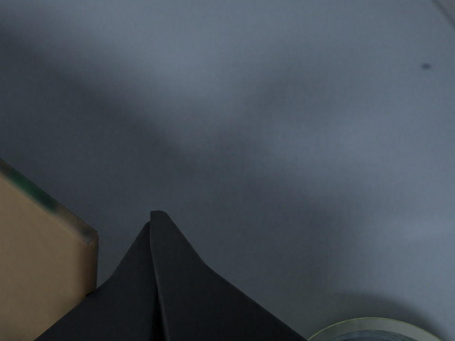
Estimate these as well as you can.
Question: Sideways distance, fingertips to the spot at pixel 333,232?
Answer: 94 millimeters to the right

Question: How far forward is the spot at pixel 333,232, measured from the fingertips along where the gripper points?
Answer: approx. 163 millimeters

Question: Distance of the spot at pixel 252,183 from the gripper fingertips?
Answer: approx. 228 millimeters

